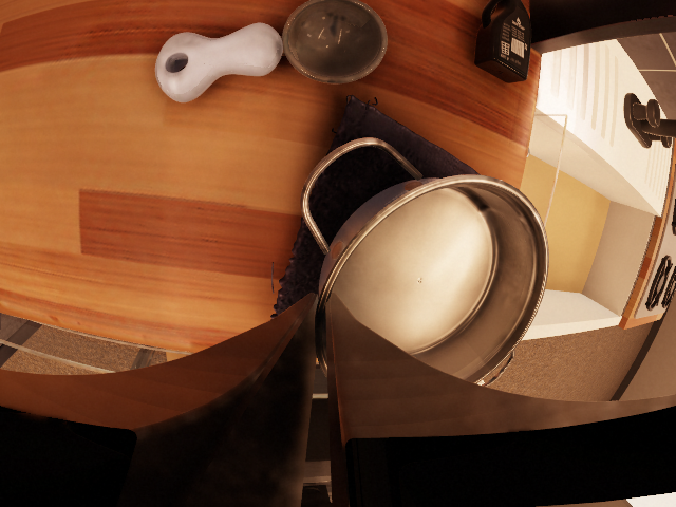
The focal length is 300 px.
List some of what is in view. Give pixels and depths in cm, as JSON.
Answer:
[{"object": "silver metal pot", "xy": [479, 268], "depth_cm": 12.6}]

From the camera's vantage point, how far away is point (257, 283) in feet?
0.409

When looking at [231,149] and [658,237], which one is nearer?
[231,149]

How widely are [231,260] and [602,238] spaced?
1.520 feet

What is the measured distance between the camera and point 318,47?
0.095 m

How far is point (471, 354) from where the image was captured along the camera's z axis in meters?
0.124

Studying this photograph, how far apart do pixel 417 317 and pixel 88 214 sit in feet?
0.505

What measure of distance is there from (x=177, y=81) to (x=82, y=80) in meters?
0.056

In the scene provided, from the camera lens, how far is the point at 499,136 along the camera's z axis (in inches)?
5.02

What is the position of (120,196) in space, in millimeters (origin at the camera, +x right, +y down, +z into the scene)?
(-89, -23, 98)

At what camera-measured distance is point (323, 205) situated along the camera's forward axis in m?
0.111

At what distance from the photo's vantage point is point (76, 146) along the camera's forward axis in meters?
0.085

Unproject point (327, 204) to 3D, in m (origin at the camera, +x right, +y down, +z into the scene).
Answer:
(-0.004, -0.018, 0.111)

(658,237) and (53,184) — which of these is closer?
(53,184)

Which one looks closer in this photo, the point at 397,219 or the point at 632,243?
the point at 397,219

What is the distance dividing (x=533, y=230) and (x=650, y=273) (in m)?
0.383

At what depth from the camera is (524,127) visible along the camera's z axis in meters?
0.129

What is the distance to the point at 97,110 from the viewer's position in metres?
0.083
